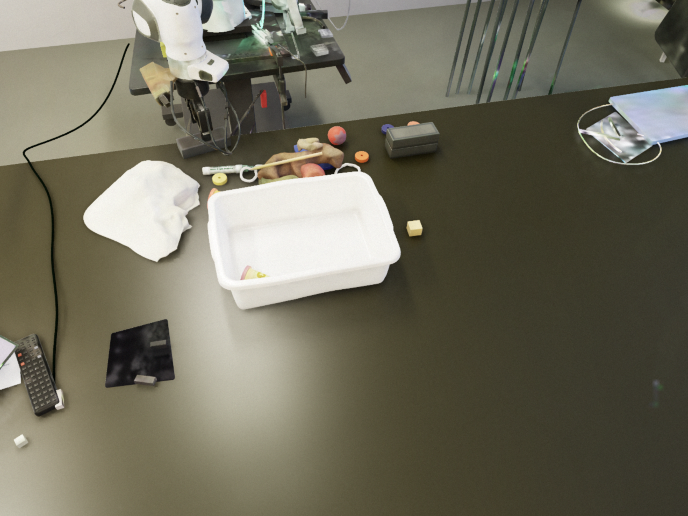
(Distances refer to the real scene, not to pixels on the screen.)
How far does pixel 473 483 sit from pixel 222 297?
23.23 inches

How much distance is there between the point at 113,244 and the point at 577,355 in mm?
994

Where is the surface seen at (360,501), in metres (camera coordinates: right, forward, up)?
(0.027, 0.887, -0.391)

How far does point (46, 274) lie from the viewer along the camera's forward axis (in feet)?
3.800

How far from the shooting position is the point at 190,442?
94.0 centimetres

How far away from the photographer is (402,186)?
1.367 metres

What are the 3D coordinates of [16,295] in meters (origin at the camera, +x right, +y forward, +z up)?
(-0.664, 1.123, -0.076)

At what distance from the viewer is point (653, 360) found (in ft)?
3.512

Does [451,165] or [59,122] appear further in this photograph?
[59,122]

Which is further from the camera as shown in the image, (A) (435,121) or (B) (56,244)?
(A) (435,121)

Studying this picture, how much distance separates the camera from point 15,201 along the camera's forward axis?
4.238 feet

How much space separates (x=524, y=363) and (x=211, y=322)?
0.613 metres

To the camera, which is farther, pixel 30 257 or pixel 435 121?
pixel 435 121

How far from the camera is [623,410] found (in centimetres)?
100.2

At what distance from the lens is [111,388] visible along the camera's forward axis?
0.999 meters

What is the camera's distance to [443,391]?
1015 mm

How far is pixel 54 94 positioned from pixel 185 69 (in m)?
1.968
